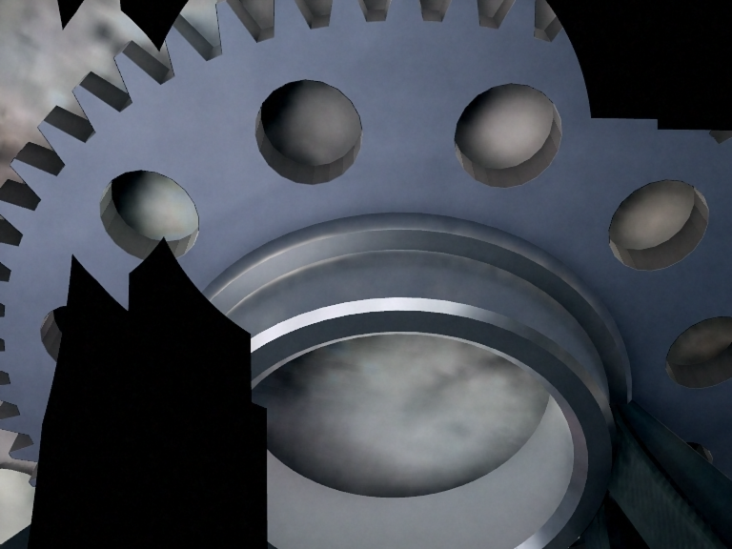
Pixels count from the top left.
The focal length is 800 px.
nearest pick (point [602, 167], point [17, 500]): point [602, 167]
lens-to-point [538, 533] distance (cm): 11
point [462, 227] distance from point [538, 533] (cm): 5
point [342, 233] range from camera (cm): 9
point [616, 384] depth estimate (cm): 11
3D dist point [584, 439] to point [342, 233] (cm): 4
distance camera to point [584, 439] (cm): 10
